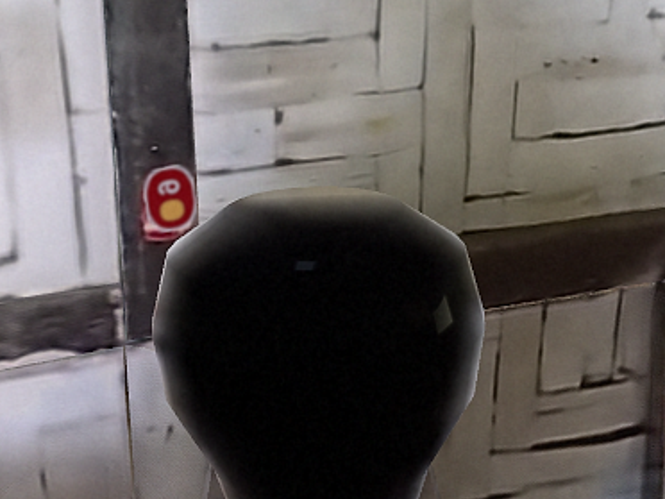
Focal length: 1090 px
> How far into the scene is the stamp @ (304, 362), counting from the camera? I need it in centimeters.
10.1
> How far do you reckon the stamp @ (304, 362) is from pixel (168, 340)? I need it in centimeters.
1.6
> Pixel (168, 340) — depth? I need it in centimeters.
10.8
